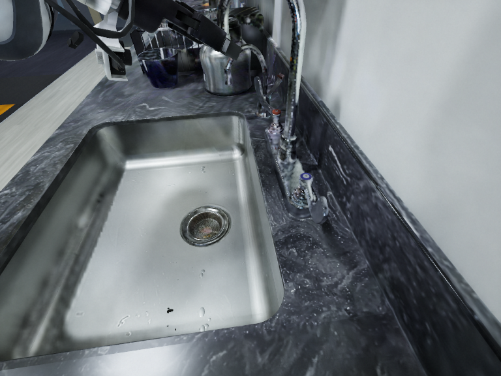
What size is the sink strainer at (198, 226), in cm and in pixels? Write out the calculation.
Real size ≈ 10.9 cm
Opposite edges: (182, 226), (228, 226)
Apparent size = 228 - 182 = 46 px
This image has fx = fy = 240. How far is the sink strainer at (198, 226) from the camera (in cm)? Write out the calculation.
Depth = focal length · real size / apparent size = 240 · 10.9 / 46 = 56.9 cm
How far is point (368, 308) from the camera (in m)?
0.277
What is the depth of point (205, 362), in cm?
24.4
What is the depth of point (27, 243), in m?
0.384
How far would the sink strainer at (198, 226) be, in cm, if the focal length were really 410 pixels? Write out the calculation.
Depth = focal length · real size / apparent size = 410 · 10.9 / 46 = 97.2 cm
